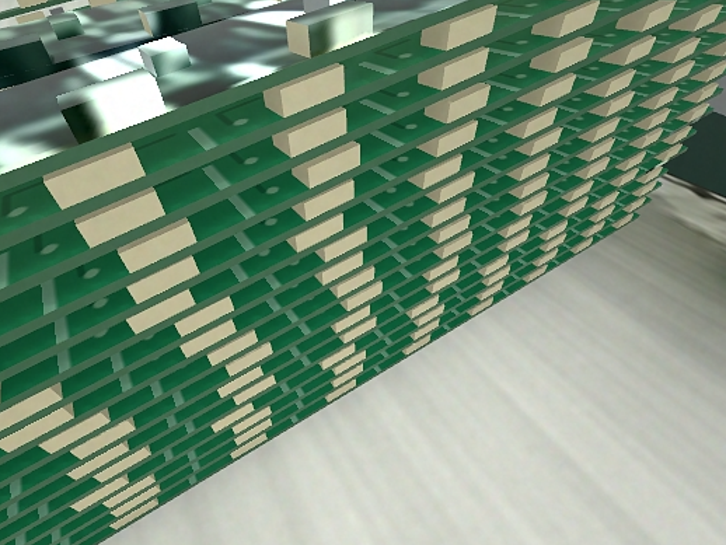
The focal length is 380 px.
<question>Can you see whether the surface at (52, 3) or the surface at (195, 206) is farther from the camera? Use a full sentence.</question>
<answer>Of the surface at (52, 3) and the surface at (195, 206), the one with the larger depth is the surface at (52, 3).</answer>
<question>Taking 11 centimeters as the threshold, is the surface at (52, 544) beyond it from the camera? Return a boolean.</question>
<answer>False</answer>
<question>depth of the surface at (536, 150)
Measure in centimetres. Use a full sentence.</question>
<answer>The picture puts the surface at (536, 150) at a depth of 7.3 centimeters.</answer>
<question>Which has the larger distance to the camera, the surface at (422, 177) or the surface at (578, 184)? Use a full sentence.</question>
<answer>When the surface at (422, 177) and the surface at (578, 184) are compared by camera distance, the farther is the surface at (578, 184).</answer>
